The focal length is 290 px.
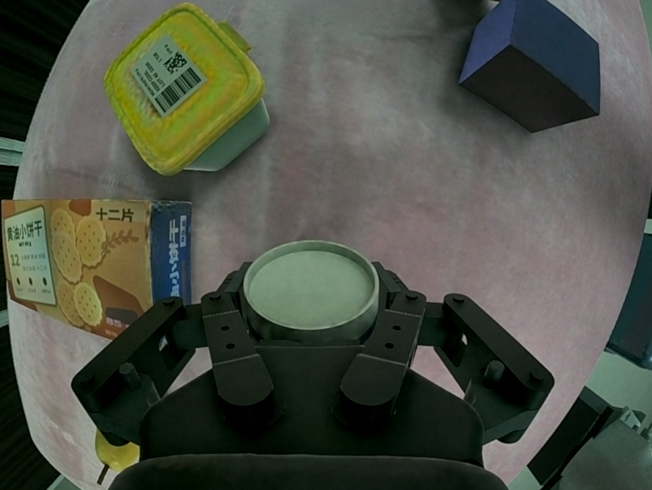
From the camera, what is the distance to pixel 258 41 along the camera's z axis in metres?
0.17

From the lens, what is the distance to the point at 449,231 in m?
0.19

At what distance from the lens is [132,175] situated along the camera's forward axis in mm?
185

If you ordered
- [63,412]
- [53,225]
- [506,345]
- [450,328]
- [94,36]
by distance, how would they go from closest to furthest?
[506,345]
[450,328]
[53,225]
[94,36]
[63,412]

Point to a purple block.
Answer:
(550, 90)

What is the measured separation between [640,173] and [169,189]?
47.4cm

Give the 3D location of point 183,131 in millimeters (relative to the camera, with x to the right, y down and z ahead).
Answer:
(-66, -52, 115)

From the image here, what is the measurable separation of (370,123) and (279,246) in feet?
0.36

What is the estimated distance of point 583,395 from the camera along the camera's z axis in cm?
28.1

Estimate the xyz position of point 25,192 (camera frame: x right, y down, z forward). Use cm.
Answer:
(-32.7, -5.5, 18.6)

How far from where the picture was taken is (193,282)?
194mm

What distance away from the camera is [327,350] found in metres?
0.08

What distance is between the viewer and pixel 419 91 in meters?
0.18

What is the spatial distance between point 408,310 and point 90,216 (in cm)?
18.8

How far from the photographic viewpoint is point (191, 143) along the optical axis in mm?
115

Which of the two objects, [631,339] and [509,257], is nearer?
[509,257]

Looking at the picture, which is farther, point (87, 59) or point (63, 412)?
point (63, 412)

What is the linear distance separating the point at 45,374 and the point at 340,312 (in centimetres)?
40.4
